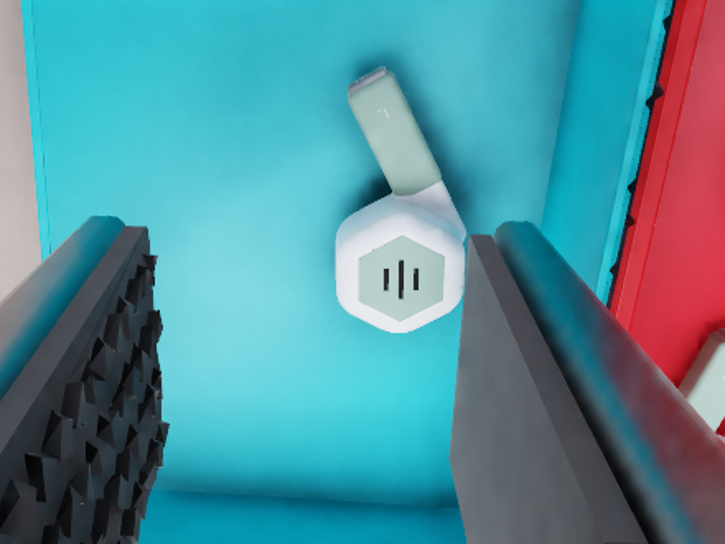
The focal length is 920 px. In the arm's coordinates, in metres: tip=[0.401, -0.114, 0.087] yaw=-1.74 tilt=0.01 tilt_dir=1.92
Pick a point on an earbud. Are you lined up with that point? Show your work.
Earbud: pixel (409, 279)
Spot straight below the gripper: (317, 226)
Error right in the image: about 0.013 m
Error up in the image: about -0.002 m
Image right, in the arm's axes = (cos(yaw), sin(yaw)) = (cos(-1.74), sin(-1.74)) = (-0.168, -0.986)
Image up, in the arm's axes = (-sin(yaw), cos(yaw)) = (0.986, -0.168)
Move = error right * image right + error up * image up = 0.013 * (-0.168, -0.986) + (-0.002) * (0.986, -0.168) = (-0.004, -0.012) m
Goal = tip + move = (0.401, -0.114) + (-0.004, -0.012) = (0.397, -0.126) m
Distance to move = sqrt((-0.004)^2 + (-0.012)^2) = 0.013 m
Lined up (within 0.02 m)? 0.013 < 0.02, so yes
